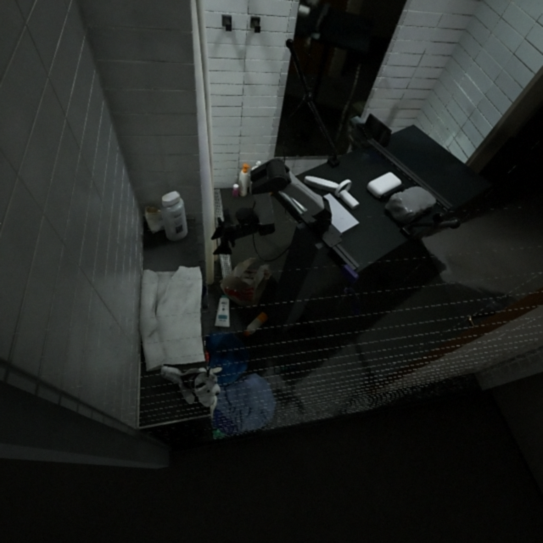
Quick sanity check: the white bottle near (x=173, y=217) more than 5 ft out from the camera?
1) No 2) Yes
1)
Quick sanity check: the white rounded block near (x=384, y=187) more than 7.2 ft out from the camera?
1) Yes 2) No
2)
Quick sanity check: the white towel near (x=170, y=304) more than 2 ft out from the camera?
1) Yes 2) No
1)
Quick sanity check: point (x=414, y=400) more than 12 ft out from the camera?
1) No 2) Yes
1)
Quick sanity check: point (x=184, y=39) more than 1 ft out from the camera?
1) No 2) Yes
2)
